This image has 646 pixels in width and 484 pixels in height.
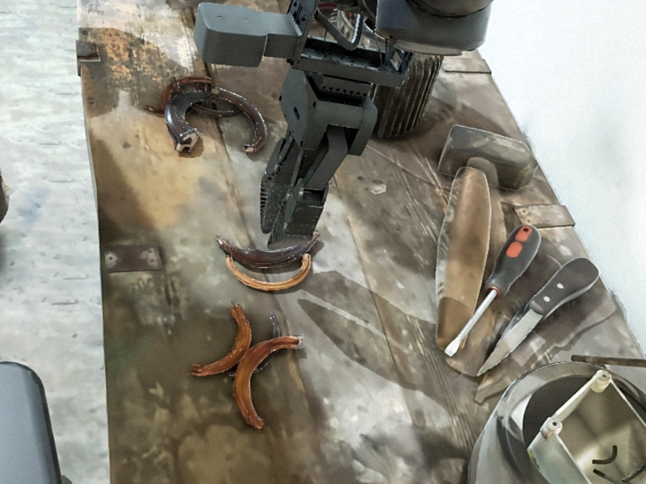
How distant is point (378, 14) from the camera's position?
56.1cm

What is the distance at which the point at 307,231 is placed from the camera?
29.18 inches

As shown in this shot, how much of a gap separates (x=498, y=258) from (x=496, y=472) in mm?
272

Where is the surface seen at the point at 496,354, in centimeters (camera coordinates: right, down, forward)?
(15.9, 10.3, 77.0)

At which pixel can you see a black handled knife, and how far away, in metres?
(563,279), 0.840 metres

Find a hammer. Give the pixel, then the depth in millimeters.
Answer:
(484,163), 932 millimeters

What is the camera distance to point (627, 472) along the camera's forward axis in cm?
67.0

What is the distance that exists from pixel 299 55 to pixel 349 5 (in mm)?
53

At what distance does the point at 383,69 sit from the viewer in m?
0.70

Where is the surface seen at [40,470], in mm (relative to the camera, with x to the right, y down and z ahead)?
(-440, 357, 1310)

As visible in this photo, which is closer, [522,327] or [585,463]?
[585,463]

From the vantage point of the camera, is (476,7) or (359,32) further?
(359,32)

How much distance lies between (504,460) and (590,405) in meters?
0.10

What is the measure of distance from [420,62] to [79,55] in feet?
1.28

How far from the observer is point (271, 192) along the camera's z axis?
2.539 feet

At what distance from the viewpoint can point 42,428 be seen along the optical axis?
4.457ft

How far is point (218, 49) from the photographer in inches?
24.21

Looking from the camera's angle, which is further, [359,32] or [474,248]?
[474,248]

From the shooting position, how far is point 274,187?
0.77 m
